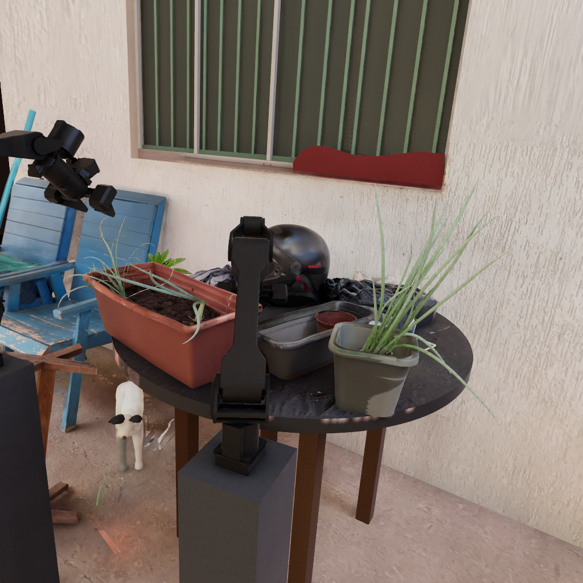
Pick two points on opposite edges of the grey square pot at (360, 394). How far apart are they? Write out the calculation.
Actual span: about 14.0 cm
Edges: (333, 355), (401, 388)
Span in pixels = sqrt((401 - 333)^2 + (388 - 355)^2) = 76 px
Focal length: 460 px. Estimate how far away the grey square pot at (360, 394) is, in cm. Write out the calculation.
Distance = focal length * actual span / span in pixels = 460 * 14.0 / 76 = 84.7 cm
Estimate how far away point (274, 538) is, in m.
0.748
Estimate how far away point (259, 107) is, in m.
1.915
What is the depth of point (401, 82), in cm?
159.8
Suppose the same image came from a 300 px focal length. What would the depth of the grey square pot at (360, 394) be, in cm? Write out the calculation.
Distance = focal length * actual span / span in pixels = 300 * 14.0 / 76 = 55.3 cm
